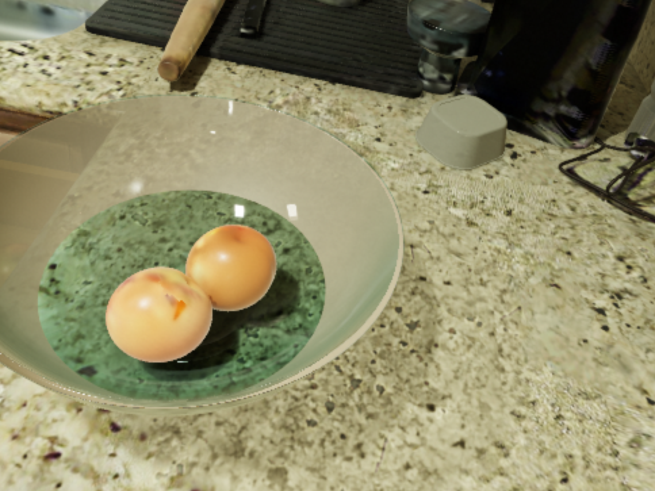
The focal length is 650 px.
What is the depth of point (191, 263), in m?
0.46
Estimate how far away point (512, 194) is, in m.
0.67
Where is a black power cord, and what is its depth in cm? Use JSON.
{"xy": [643, 153], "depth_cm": 74.7}
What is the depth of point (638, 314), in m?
0.56
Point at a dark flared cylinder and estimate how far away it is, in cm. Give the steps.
Pixel: (439, 18)
Edges: (408, 33), (474, 55)
Apparent span = sqrt((474 - 408)^2 + (55 - 33)^2) = 70 px
Real span: about 8.2 cm
Depth = focal length * real span / apparent span = 650 * 8.2 / 70 = 76.1 cm
